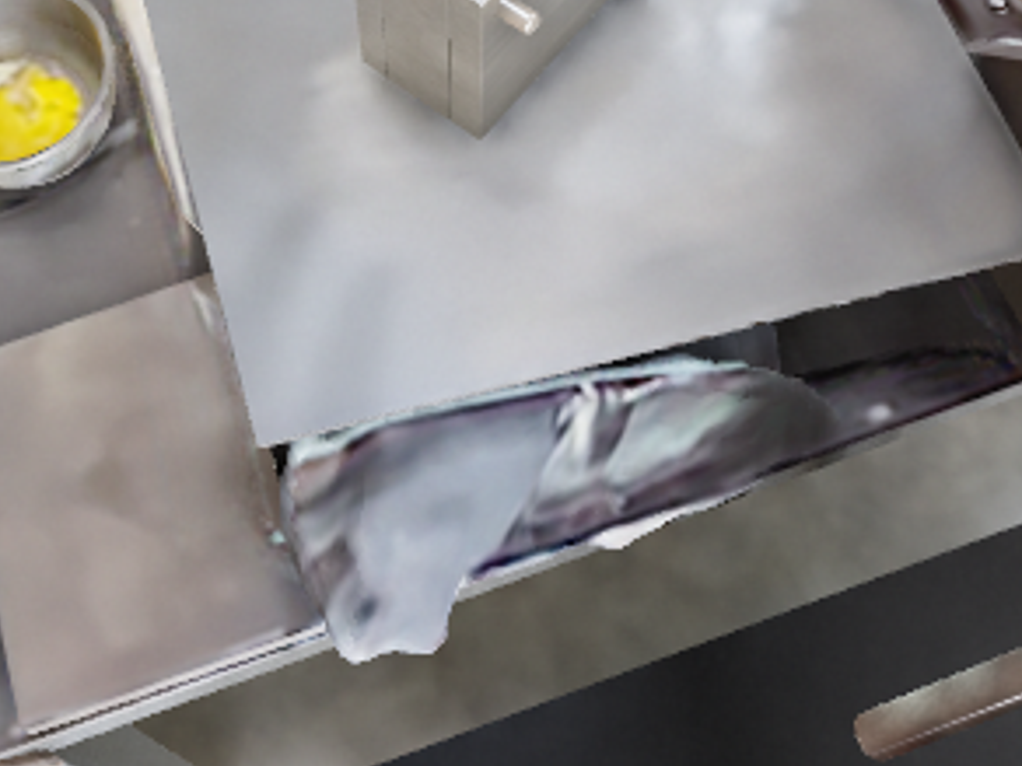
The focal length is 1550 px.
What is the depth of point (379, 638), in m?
0.590
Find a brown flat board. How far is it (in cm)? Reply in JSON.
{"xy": [176, 575], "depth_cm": 61.1}
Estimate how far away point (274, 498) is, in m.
0.621
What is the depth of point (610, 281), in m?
0.557
